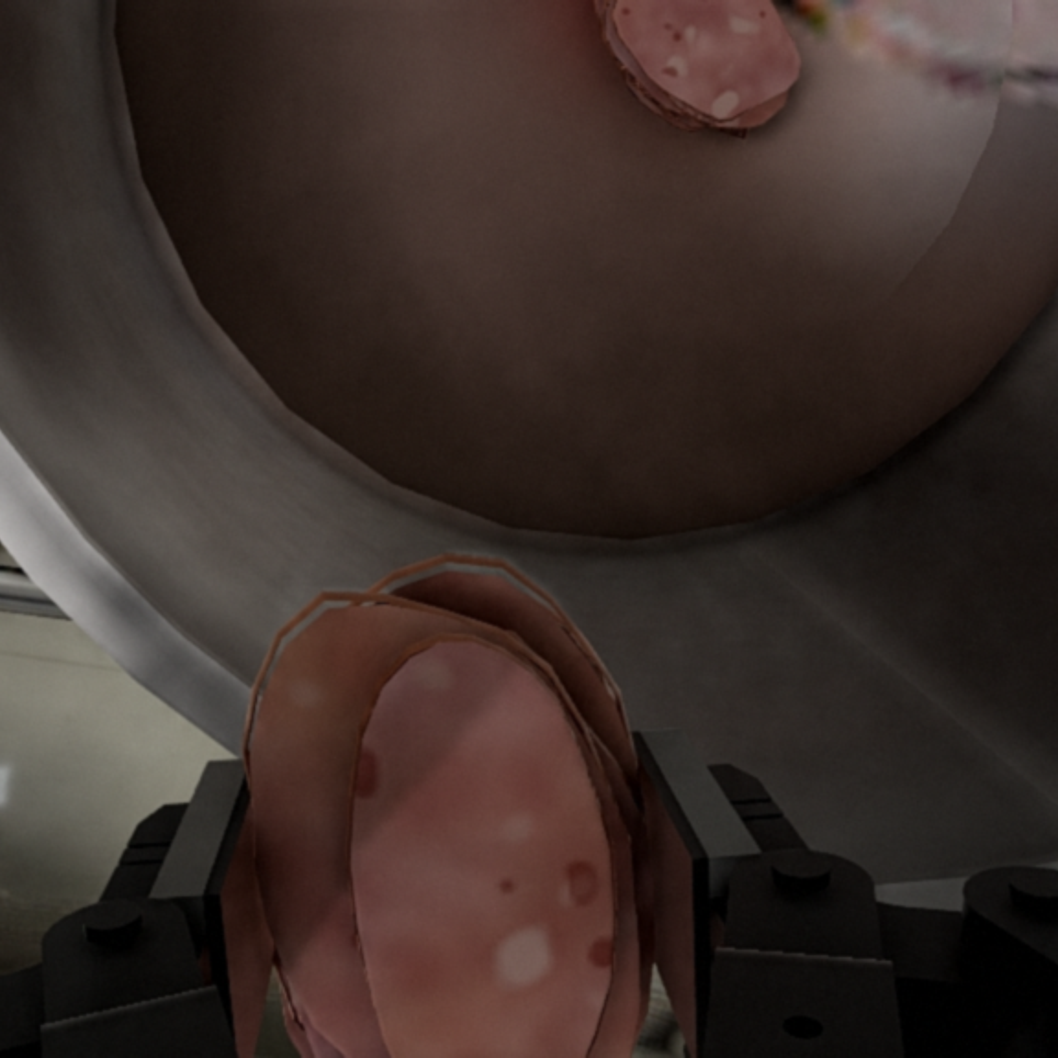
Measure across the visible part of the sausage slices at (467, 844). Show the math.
Physical size ≈ 2.7 cm
Endpoints: (345, 844), (613, 844)
Size in the image = 613 - 345 = 268 px
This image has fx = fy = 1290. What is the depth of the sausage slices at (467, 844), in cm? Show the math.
Distance from the camera = focal length * physical size / size in the image = 1290 * 2.7 / 268 = 13.0 cm
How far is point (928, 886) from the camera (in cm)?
23.3
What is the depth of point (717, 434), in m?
0.441
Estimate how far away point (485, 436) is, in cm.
43.6
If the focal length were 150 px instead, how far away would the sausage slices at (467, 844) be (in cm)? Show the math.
Distance from the camera = focal length * physical size / size in the image = 150 * 2.7 / 268 = 1.5 cm
